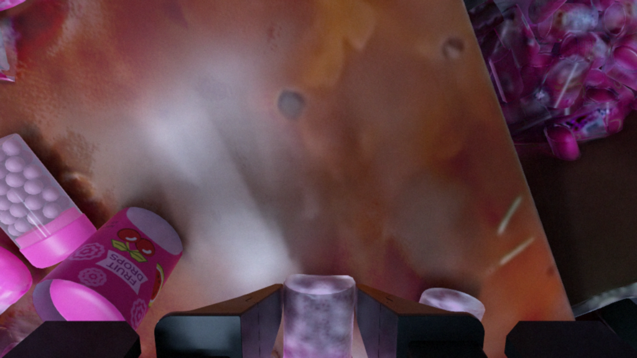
Which of these two is further from the camera: the pink cylinder located at (126,261), pixel (608,127)?

pixel (608,127)

Quick check: how far is the pink cylinder located at (126,261) from pixel (482,342)? Use centimetres. Leave out the unit.

14.5

Report the depth value at pixel (482,342). Use centimetres. Leave out the unit.

12.9

Nearer to camera: pixel (633,44), or the bare tube located at (318,306)?

bare tube located at (318,306)

Give the 3D distance separating pixel (544,206) and the bare tube located at (318,306). Use centimetres. Leave out the unit.

39.2

Which of the two, pixel (413,314) or pixel (544,206), is further from the camera?

pixel (544,206)

